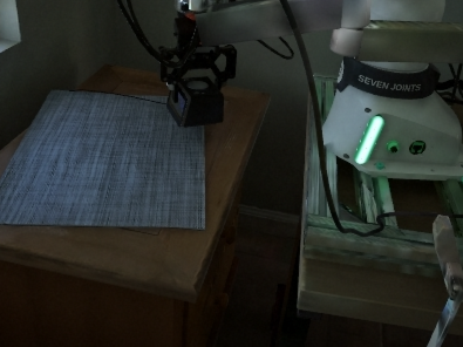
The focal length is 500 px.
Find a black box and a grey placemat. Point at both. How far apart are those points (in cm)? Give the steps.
Black box: at (191, 103), depth ≈ 89.7 cm
Grey placemat: at (102, 164), depth ≈ 87.3 cm
Difference across the image ≈ 18.9 cm
Depth difference = 89.7 − 87.3 = 2.4 cm
Straight-line distance = √(difference across the image² + depth difference²) = √(18.9² + 2.4²) = 19.1 cm
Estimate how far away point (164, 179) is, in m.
0.86
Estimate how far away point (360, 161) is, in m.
0.69
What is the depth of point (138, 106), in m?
1.07
